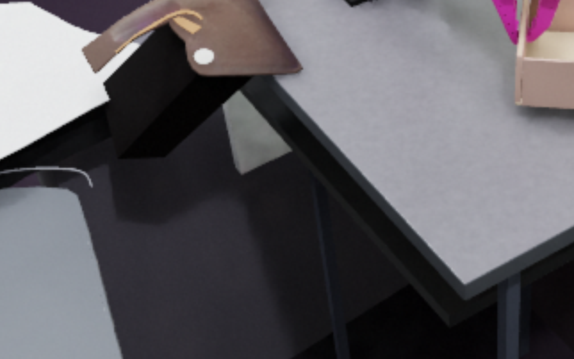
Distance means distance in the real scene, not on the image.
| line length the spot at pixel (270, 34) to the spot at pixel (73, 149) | 279 millimeters |
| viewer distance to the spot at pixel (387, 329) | 1724 millimeters |
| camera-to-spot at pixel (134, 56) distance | 1107 millimeters |
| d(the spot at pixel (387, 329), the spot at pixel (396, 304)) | 50 millimeters |
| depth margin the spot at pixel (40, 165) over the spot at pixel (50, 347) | 201 millimeters |
